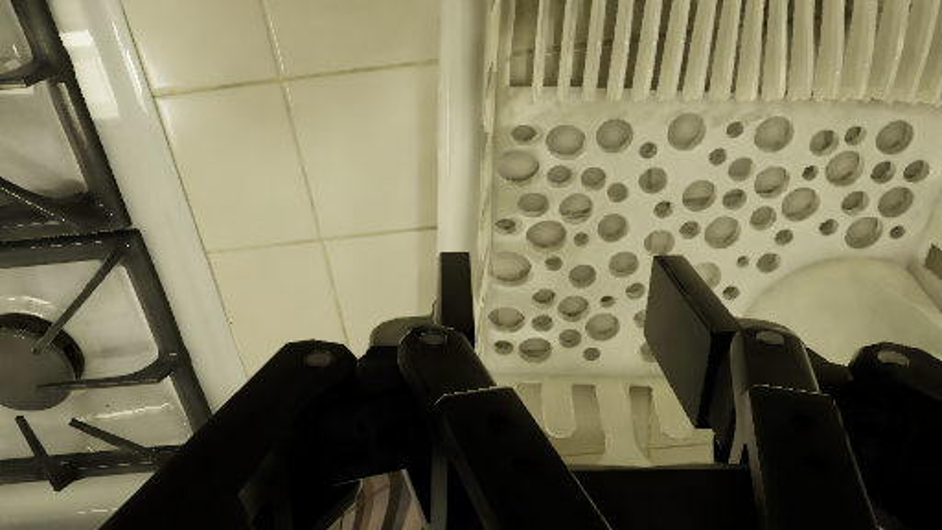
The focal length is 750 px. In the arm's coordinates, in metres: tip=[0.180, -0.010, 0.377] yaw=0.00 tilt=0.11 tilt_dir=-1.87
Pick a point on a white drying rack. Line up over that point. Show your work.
White drying rack: pixel (891, 297)
Spot straight below the gripper: (504, 16)
Error right in the image ≈ 0.250 m
Error up in the image ≈ -0.153 m
Image right, in the arm's axes = (cos(yaw), sin(yaw)) = (cos(0.00), sin(0.00)) = (1.000, 0.000)
Image up, in the arm's axes = (-sin(yaw), cos(yaw)) = (0.000, 1.000)
Move = error right × image right + error up × image up = 0.250 × (1.000, 0.000) + (-0.153) × (0.000, 1.000) = (0.250, -0.153) m
New position = tip + move = (0.180, -0.010) + (0.250, -0.153) = (0.430, -0.163) m
Length of the move = √(0.250² + (-0.153)²) = 0.293 m
Lined up before moving (within 0.02 m)? 0.293 ≥ 0.02, so no
